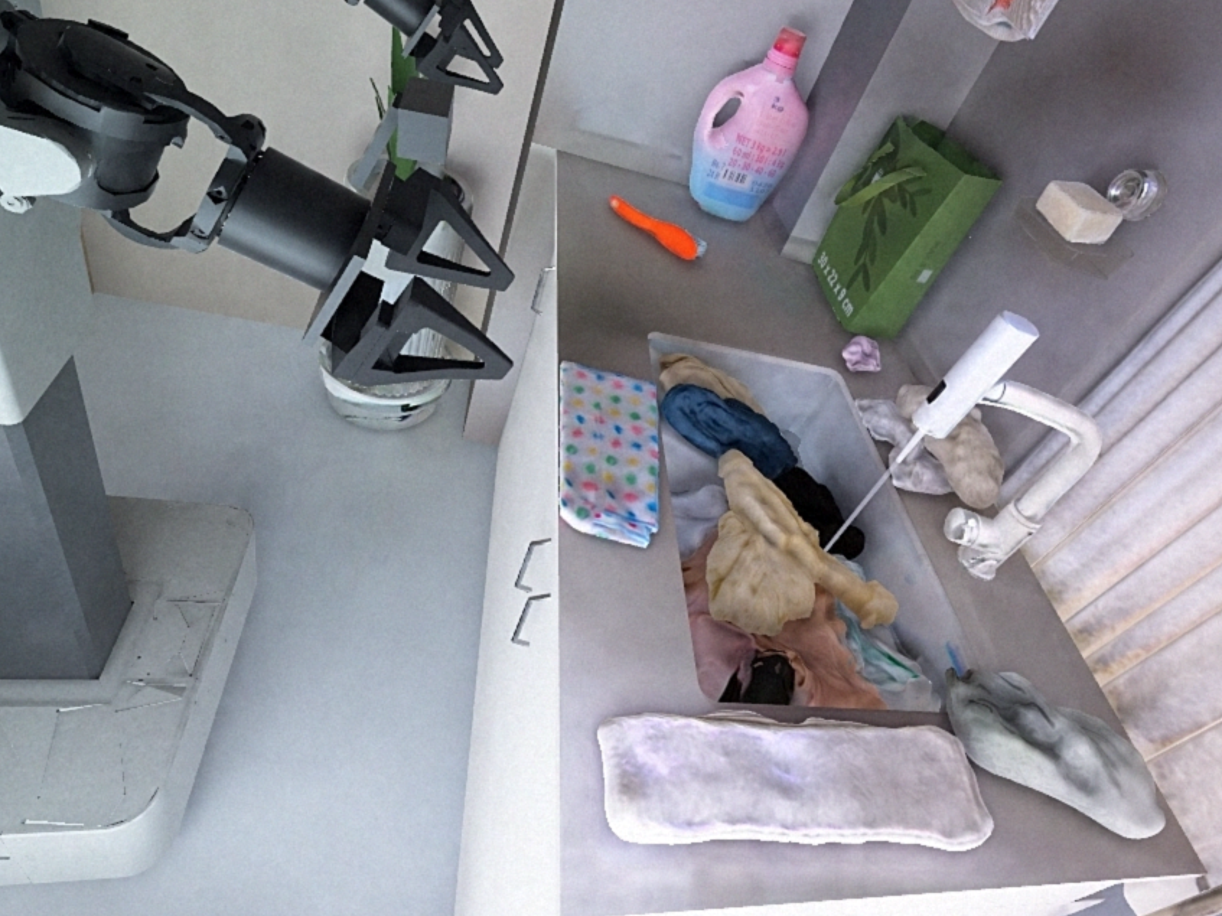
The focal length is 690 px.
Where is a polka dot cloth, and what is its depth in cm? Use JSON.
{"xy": [602, 501], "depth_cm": 70.4}
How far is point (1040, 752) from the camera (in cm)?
61.6
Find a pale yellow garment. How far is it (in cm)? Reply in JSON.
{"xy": [762, 550], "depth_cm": 78.3}
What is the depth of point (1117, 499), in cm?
79.7
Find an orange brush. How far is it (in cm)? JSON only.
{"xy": [680, 243], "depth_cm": 115.1}
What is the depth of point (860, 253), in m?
1.150
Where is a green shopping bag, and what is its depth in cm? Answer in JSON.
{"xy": [880, 284], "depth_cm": 109.0}
